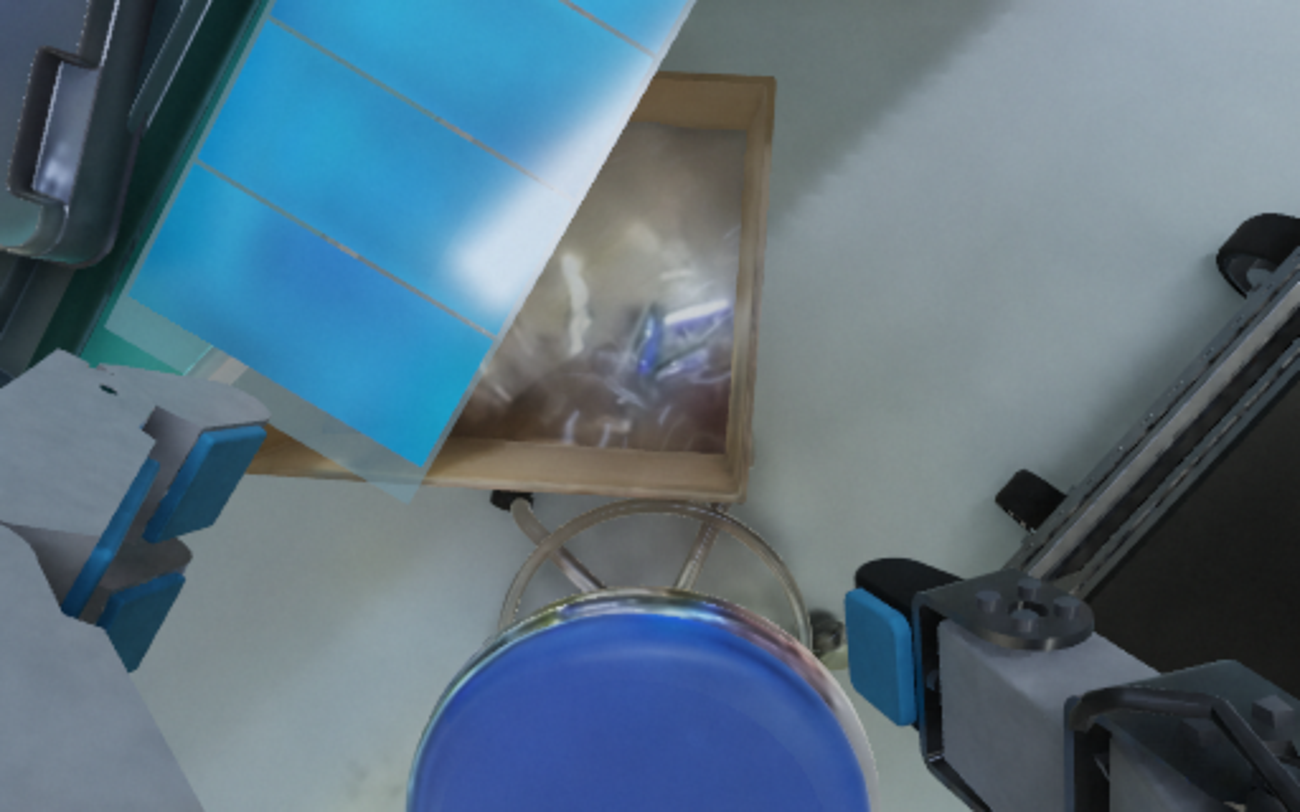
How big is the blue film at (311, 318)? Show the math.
Physical size ≈ 9.6 cm
Edge pixels: (160, 229), (457, 403)
Size in the image = sqrt((457 - 160)^2 + (403 - 229)^2) = 344 px
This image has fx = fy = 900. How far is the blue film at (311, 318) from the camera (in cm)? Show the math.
Distance from the camera = focal length * physical size / size in the image = 900 * 9.6 / 344 = 25.1 cm
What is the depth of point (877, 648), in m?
0.164
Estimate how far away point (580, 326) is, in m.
0.808
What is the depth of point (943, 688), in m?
0.152
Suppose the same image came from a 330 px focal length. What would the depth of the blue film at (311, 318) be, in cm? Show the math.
Distance from the camera = focal length * physical size / size in the image = 330 * 9.6 / 344 = 9.2 cm
